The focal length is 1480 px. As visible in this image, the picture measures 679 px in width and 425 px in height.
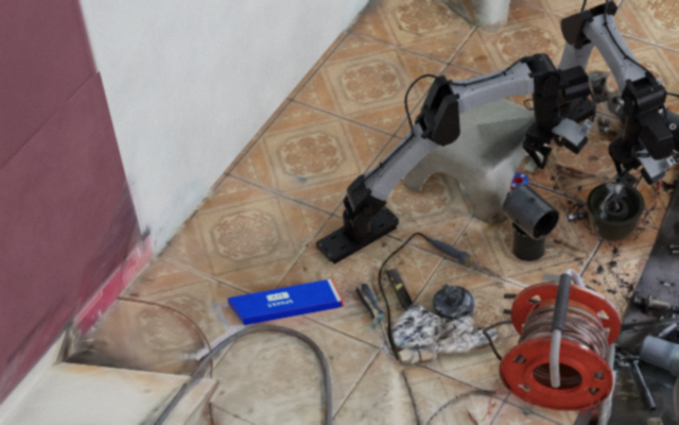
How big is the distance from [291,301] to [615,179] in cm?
81.1

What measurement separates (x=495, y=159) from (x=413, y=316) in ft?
1.40

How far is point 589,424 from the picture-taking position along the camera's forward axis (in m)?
3.09

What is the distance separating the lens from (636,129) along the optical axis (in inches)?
128.94

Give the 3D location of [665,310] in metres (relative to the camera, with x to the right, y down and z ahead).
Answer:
(0.723, 0.217, 3.280)

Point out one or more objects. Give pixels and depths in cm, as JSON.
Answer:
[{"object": "grey motor housing", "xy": [540, 220], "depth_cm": 335.4}, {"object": "red cable reel", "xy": [543, 351], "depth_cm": 294.9}, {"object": "dark green housing", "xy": [607, 211], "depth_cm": 339.9}, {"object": "blue grey soldering iron", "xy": [454, 254], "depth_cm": 341.5}, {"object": "mottled rag", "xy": [433, 333], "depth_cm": 325.1}, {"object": "blue carton", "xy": [301, 303], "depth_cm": 333.9}]

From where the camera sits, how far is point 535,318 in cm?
302.8

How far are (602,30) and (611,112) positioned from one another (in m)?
0.42

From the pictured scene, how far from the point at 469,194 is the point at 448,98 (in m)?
0.35

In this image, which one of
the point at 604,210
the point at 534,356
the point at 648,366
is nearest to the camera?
the point at 534,356

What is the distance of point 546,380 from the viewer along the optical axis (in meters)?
3.08

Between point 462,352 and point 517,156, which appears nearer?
point 462,352

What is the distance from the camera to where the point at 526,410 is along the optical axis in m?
3.11

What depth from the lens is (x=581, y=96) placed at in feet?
10.92

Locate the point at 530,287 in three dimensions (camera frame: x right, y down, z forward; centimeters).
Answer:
(39.4, 15.4, 304.7)

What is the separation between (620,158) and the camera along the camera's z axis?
333.7 centimetres

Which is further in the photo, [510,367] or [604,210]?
[604,210]

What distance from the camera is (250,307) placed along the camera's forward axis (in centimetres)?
334.0
